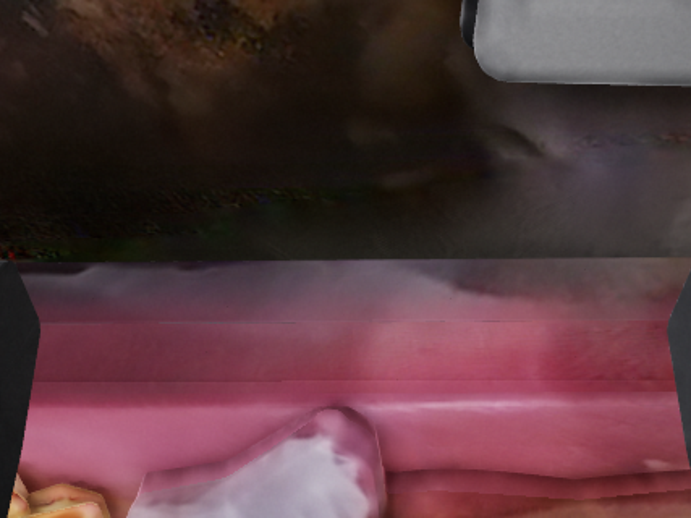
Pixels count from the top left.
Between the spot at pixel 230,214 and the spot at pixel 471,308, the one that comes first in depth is the spot at pixel 471,308.
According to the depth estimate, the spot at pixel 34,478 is 644 millimeters from the camera.
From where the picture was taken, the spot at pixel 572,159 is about 1176 millimeters away.
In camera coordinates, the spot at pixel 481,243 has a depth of 1305 millimeters.
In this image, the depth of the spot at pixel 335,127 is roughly 1148 millimeters.
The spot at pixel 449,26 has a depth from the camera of 1030 millimeters.
